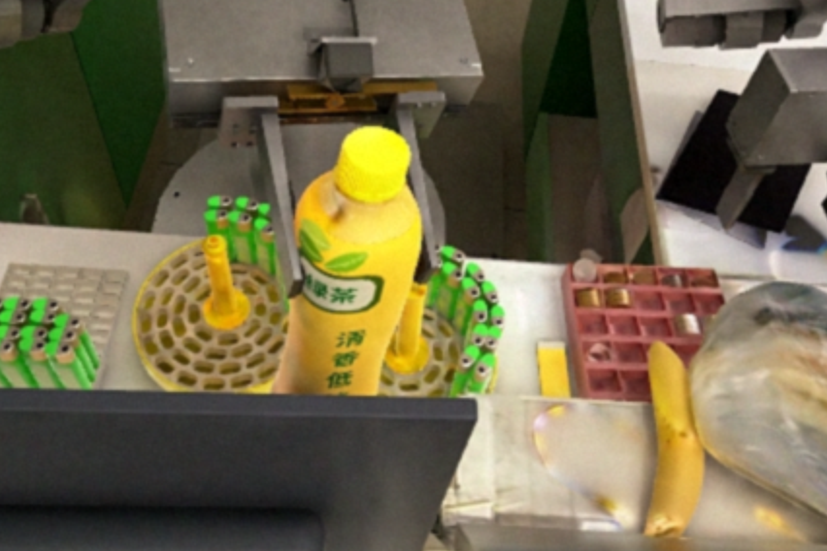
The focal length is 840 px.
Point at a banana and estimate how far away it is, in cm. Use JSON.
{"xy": [670, 375], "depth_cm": 65.3}
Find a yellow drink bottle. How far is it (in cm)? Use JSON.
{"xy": [330, 334], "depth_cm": 40.2}
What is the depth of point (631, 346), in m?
0.740
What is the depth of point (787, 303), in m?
0.713
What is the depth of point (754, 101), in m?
0.627
